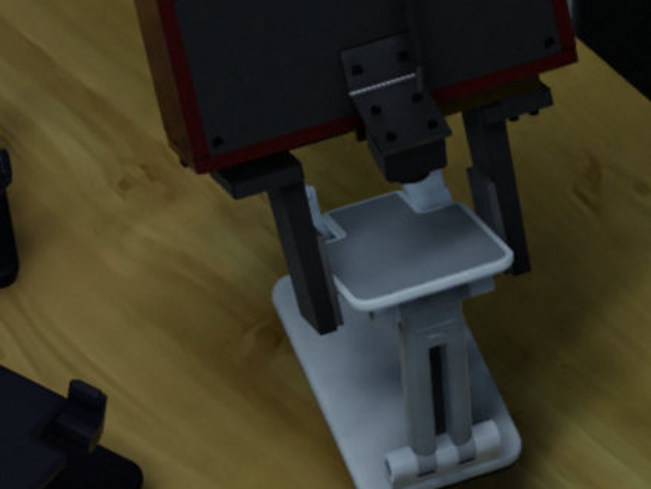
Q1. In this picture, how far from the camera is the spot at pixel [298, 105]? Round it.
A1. 7 feet.

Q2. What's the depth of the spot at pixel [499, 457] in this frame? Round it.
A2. 8 feet.

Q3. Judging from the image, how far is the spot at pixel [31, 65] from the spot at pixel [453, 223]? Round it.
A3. 1 foot.

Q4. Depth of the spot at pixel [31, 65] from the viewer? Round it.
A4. 8 feet.

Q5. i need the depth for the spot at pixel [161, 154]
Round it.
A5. 8 feet.

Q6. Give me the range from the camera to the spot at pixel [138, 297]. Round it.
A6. 8 feet.

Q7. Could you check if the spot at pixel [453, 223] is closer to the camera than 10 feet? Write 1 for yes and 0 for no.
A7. 1

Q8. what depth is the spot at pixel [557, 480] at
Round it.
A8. 8 feet.

